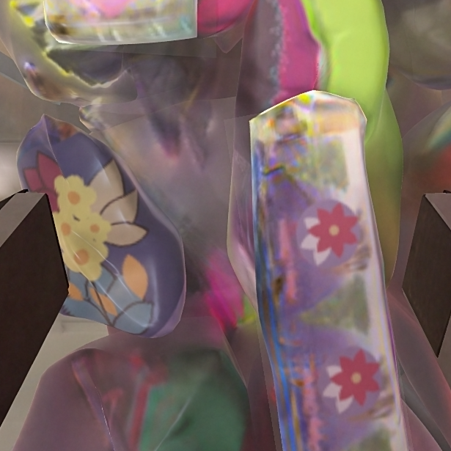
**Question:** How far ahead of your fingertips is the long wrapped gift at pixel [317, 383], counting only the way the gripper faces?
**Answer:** 0.022 m

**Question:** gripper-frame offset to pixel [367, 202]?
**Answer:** right 0.052 m, down 0.030 m and forward 0.059 m

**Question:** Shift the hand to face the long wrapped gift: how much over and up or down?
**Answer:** right 0.031 m and down 0.090 m

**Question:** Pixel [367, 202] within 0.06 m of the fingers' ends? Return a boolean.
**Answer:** false

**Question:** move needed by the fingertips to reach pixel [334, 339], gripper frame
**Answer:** right 0.038 m, down 0.076 m and forward 0.031 m

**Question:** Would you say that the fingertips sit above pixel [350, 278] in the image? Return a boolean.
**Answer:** true

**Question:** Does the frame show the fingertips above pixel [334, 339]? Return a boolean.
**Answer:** true

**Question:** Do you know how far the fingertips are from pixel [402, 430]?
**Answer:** 0.128 m

